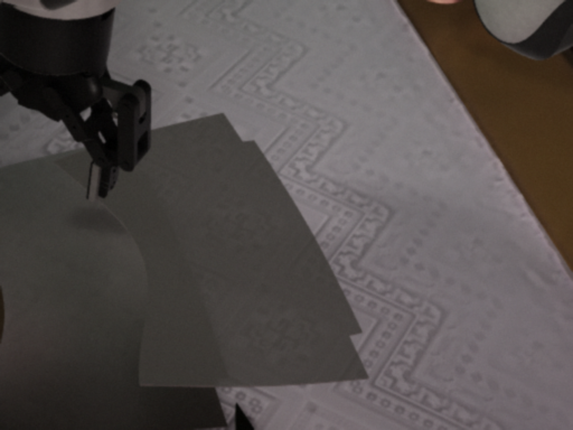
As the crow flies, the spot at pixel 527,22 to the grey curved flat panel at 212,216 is 0.286 metres.
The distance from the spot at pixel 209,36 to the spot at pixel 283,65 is 0.076 metres.
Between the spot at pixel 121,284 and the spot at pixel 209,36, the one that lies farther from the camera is the spot at pixel 209,36.
